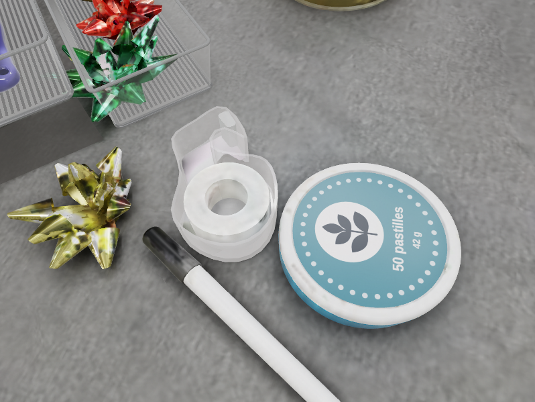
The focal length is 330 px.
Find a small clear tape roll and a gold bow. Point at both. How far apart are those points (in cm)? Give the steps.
Small clear tape roll: at (219, 182), depth ~ 16.9 cm
Gold bow: at (102, 216), depth ~ 18.4 cm
Difference across the image ~ 6.7 cm
Depth difference = 18.4 - 16.9 = 1.5 cm
Total distance = sqrt(difference across the image**2 + depth difference**2) = sqrt(6.7**2 + 1.5**2) = 6.9 cm
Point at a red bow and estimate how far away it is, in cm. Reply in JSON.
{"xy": [135, 17], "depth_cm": 23.2}
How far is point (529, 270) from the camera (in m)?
0.156
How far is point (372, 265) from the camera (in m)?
0.142
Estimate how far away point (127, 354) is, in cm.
15.4
